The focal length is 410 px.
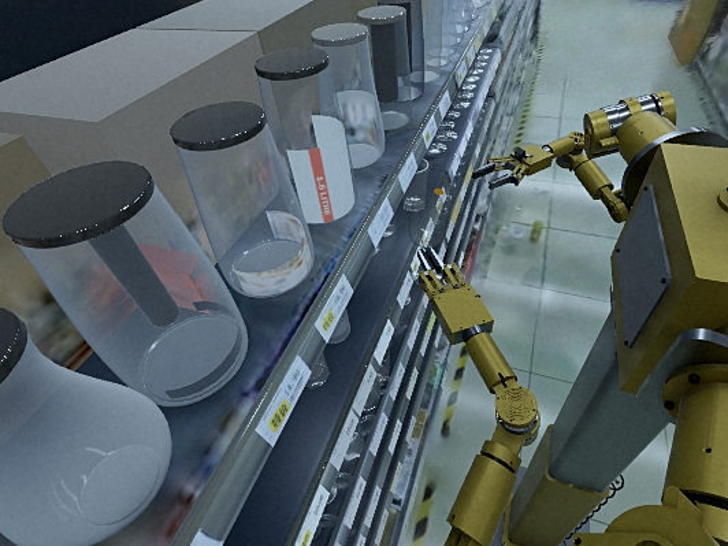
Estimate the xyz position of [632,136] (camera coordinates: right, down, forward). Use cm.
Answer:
(53.9, -27.4, 77.4)

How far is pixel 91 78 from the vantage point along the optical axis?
1.640 ft

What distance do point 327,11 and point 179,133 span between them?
50.0cm

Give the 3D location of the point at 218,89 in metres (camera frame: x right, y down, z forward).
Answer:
(-0.191, -0.243, 0.539)

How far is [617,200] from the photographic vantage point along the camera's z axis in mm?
1099

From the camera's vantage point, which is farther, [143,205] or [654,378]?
[654,378]

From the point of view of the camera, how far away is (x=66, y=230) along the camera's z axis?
0.295 m

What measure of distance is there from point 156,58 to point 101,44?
0.148 meters

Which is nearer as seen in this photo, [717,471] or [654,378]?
[717,471]

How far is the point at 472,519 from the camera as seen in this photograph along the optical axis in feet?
1.842

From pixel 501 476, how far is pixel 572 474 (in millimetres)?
589

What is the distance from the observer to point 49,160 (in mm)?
481

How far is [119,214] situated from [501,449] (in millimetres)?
578

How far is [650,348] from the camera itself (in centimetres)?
52.0

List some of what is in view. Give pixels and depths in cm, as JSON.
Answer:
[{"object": "clear container", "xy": [241, 175], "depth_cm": 42.5}, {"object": "lidded glass container", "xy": [37, 463], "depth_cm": 28.2}]

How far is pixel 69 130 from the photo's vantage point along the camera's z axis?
1.406ft

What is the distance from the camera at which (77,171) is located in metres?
0.355

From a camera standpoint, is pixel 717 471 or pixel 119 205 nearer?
pixel 119 205
